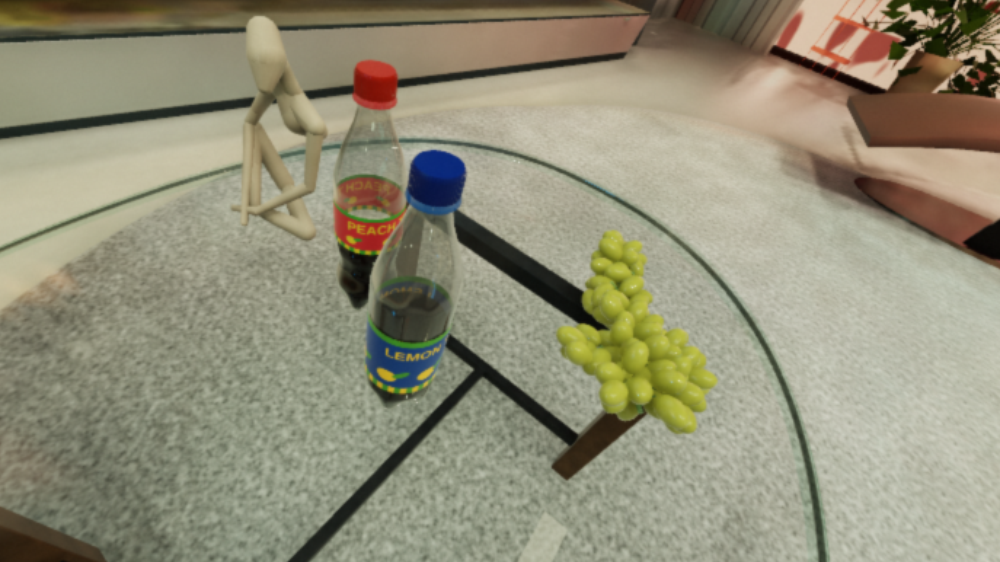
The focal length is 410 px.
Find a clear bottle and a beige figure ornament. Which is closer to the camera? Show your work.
Clear bottle: pixel (431, 278), depth ≈ 23.7 cm
Beige figure ornament: pixel (275, 73), depth ≈ 35.6 cm
Depths: 23.7 < 35.6
Closer: clear bottle
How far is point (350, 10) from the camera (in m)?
1.524
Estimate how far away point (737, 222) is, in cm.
145.5
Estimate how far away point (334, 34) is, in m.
1.405
